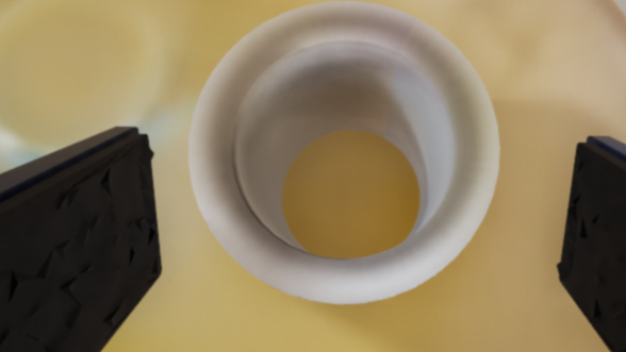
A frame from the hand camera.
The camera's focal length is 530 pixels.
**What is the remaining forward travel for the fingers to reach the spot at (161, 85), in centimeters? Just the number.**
3.9

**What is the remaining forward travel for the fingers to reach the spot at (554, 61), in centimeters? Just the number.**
4.3

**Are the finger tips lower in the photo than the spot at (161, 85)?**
yes

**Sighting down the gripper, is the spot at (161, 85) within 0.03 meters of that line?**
no

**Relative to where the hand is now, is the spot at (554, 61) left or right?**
right

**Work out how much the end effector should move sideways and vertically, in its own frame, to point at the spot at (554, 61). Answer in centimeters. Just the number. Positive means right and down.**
(4.5, -2.1)

